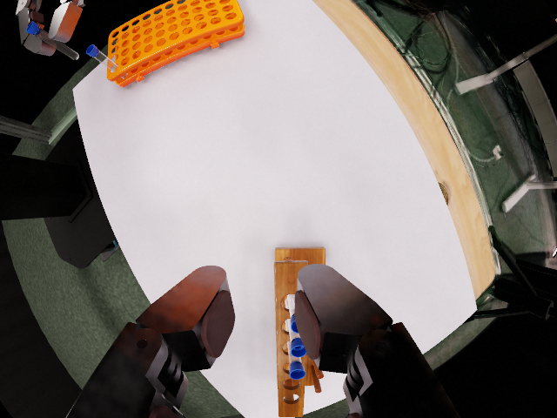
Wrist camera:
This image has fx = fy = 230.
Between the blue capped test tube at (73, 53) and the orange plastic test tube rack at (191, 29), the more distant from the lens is the orange plastic test tube rack.
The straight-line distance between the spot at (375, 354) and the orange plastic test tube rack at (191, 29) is 452 millimeters.
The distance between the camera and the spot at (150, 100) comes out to 306 millimeters.
